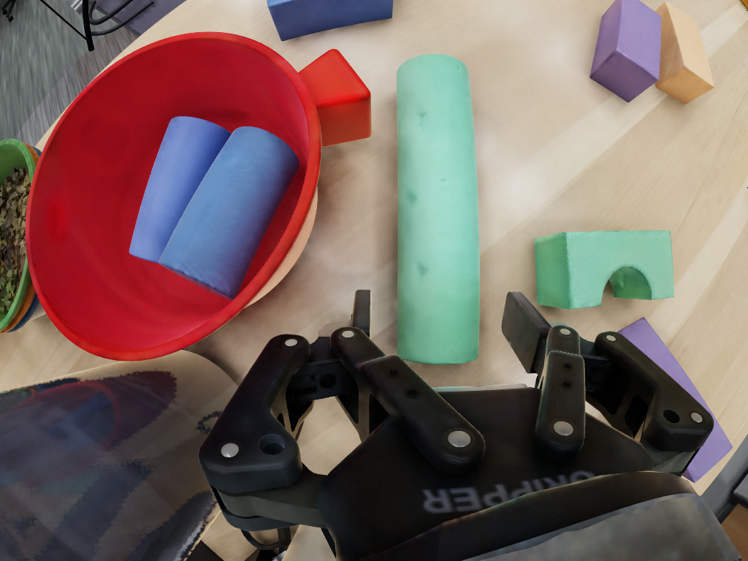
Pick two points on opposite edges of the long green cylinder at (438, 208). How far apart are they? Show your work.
Physical span ~ 3.8 cm
Edges: (398, 208), (478, 208)
Span in the image = 478 - 398 = 80 px
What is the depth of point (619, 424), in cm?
9.9
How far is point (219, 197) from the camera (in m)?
0.141
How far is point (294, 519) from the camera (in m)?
0.068
